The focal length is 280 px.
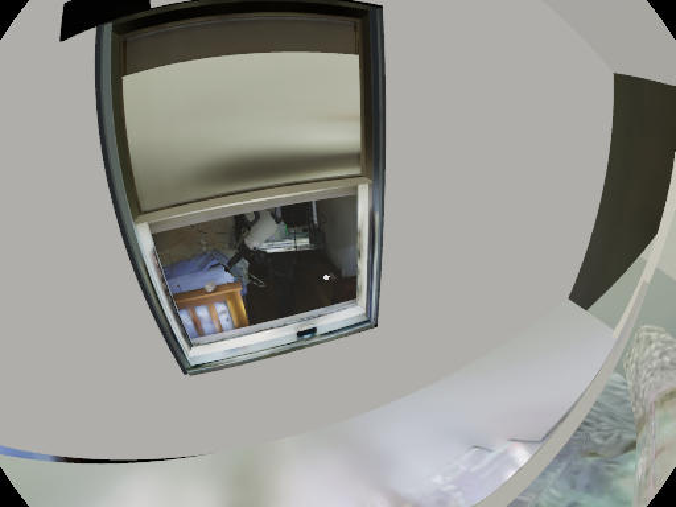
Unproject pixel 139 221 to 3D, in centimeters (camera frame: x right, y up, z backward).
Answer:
(-65.5, 10.7, -74.0)

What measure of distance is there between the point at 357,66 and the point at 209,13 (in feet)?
1.86

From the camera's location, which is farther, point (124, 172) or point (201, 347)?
point (201, 347)

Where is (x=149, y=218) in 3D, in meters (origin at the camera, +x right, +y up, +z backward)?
(-0.617, 0.115, -0.753)

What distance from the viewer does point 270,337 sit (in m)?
1.19

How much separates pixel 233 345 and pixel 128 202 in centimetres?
74.4

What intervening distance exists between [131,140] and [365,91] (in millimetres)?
830

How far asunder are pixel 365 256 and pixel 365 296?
0.22m

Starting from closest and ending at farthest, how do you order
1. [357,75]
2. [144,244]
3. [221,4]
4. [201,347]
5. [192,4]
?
1. [192,4]
2. [221,4]
3. [144,244]
4. [357,75]
5. [201,347]

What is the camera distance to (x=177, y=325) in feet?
3.21

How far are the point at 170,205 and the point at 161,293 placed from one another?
36.1 centimetres

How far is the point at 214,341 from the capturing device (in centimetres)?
108.8

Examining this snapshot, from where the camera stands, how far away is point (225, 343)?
3.628 feet

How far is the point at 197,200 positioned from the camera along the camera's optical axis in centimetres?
80.7

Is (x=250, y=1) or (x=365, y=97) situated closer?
(x=250, y=1)

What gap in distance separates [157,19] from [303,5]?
46.9 centimetres

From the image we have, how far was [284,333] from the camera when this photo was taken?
1.21m

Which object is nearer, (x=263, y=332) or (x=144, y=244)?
(x=144, y=244)

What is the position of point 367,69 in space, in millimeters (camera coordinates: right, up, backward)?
(105, 653, -822)

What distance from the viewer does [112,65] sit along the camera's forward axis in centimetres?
49.4

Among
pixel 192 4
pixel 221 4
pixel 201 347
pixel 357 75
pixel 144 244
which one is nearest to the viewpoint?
pixel 192 4

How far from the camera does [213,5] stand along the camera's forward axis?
53.9 centimetres

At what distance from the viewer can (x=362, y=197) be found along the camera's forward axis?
107.6cm
